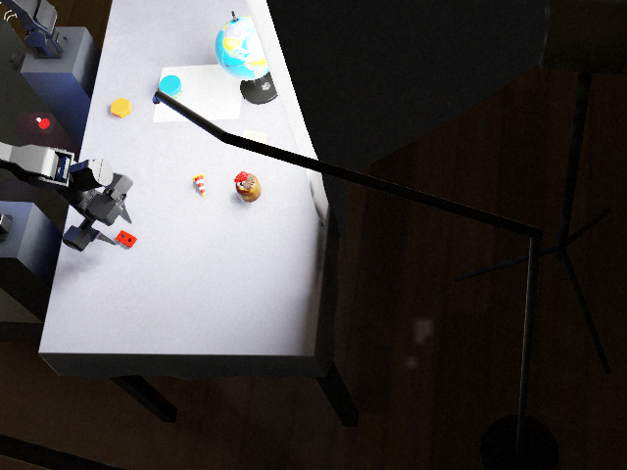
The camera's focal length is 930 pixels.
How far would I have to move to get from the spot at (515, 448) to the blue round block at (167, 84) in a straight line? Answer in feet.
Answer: 4.2
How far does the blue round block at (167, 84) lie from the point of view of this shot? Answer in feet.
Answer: 7.1
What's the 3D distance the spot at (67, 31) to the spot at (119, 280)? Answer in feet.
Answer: 2.4
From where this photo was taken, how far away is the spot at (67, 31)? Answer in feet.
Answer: 7.7
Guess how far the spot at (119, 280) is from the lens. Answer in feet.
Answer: 6.6
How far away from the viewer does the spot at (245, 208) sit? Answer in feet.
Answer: 6.7
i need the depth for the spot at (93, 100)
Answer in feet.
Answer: 7.3
